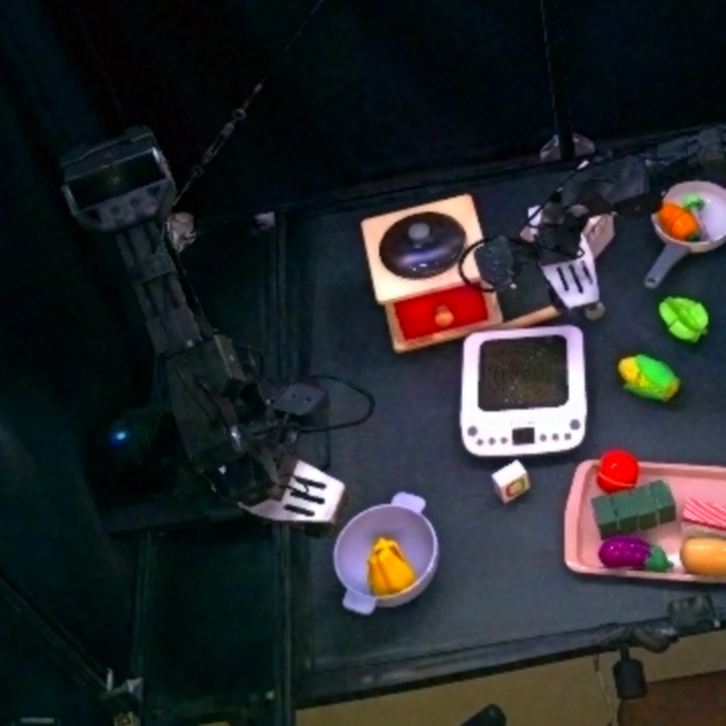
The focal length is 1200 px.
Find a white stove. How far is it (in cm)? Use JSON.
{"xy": [543, 370], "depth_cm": 149.9}
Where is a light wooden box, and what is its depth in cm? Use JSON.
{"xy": [426, 309], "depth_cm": 154.8}
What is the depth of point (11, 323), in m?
1.364
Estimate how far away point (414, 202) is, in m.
1.763
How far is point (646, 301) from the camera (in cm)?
158.6
